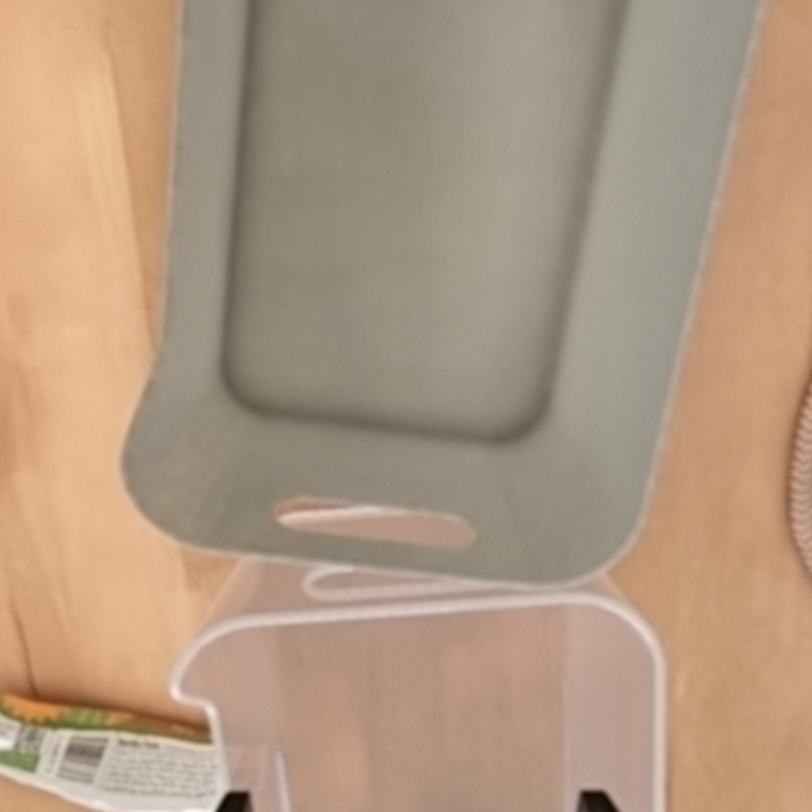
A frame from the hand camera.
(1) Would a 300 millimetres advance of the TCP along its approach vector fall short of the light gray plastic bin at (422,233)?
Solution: No.
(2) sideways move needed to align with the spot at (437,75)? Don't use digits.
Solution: Eleven millimetres to the right.
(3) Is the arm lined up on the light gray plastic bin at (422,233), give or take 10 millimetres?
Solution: No.
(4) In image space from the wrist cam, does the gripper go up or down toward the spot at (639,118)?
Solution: Up.
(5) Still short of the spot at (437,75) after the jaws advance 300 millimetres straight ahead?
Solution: No.
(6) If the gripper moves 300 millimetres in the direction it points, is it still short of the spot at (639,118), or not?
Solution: No.
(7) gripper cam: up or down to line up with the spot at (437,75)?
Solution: Up.
